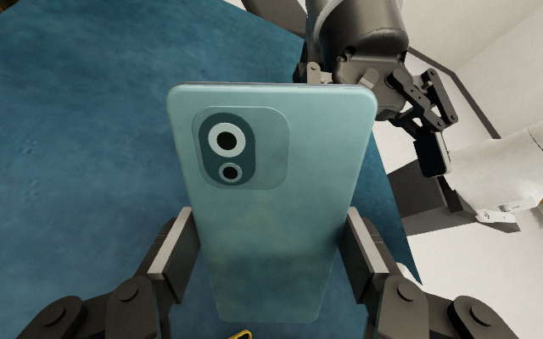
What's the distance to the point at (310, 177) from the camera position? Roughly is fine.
0.08 meters
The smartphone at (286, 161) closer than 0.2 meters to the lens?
yes
